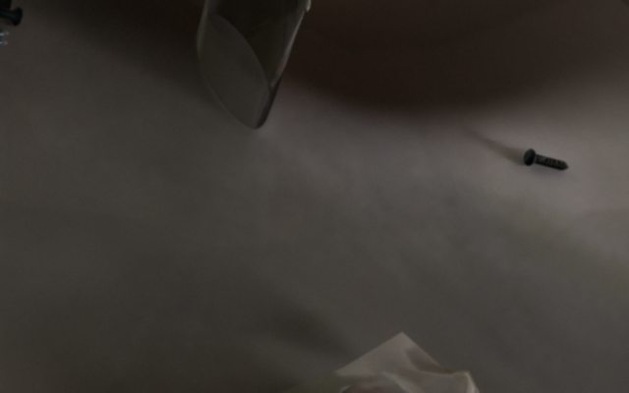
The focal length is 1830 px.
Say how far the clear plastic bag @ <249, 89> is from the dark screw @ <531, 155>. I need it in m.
0.125

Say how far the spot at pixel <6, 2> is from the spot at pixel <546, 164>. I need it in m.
0.216

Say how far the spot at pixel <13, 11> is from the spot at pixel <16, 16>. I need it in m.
0.002

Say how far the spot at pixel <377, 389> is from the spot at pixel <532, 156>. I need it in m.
0.188

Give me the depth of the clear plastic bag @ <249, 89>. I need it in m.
0.639

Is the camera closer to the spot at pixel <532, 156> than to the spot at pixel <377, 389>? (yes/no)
no

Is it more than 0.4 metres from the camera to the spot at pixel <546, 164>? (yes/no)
yes

